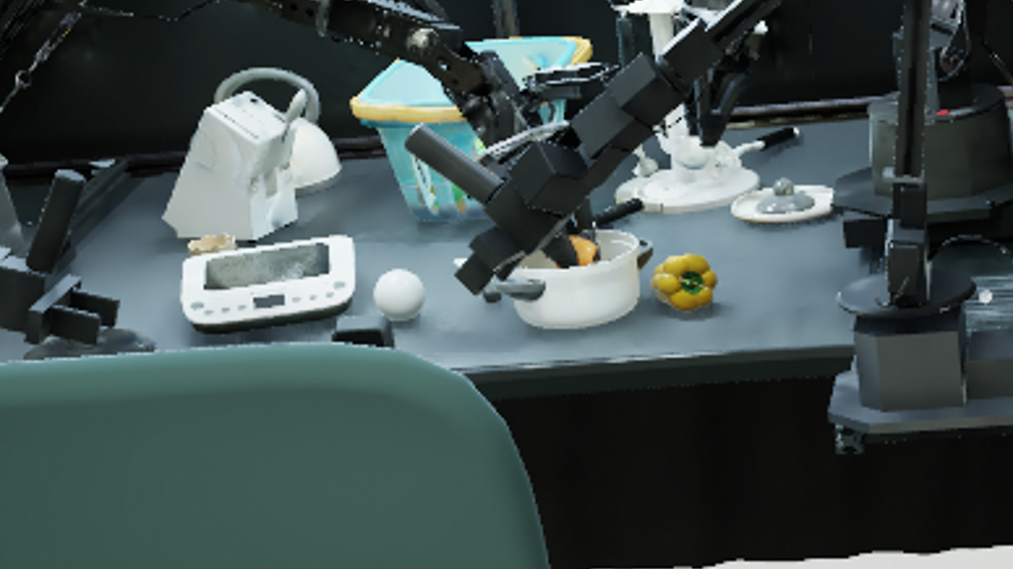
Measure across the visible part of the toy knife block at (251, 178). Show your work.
True size ≈ 11.2 cm
Edge pixels: (188, 154), (295, 195)
Apparent size = √((295 - 188)² + (195 - 154)²) = 115 px
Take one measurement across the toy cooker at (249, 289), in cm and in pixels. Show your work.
True size ≈ 15.4 cm
Edge pixels: (180, 299), (354, 275)
Apparent size = √((354 - 180)² + (299 - 275)²) = 176 px
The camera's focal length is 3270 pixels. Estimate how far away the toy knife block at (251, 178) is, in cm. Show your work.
Depth = focal length · true size / apparent size = 3270 · 11.2 / 115 = 318.5 cm
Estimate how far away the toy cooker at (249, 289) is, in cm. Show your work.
Depth = focal length · true size / apparent size = 3270 · 15.4 / 176 = 286.1 cm
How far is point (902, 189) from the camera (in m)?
2.413
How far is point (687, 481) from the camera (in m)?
3.564
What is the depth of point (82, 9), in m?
2.915
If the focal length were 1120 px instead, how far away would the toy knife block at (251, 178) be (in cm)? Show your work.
Depth = focal length · true size / apparent size = 1120 · 11.2 / 115 = 109.1 cm
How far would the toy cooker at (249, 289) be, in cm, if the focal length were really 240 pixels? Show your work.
Depth = focal length · true size / apparent size = 240 · 15.4 / 176 = 21.0 cm
